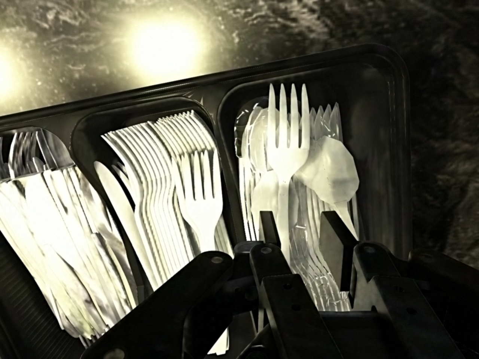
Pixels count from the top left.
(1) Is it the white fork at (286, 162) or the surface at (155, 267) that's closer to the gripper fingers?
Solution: the white fork at (286, 162)
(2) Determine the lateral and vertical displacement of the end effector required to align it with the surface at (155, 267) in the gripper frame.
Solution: left: 9.3 cm / down: 6.8 cm
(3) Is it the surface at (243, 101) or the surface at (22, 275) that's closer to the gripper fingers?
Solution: the surface at (243, 101)
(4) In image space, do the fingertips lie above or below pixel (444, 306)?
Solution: above
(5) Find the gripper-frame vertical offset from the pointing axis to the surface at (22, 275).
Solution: down: 7.8 cm
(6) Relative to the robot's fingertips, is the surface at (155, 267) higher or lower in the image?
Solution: lower
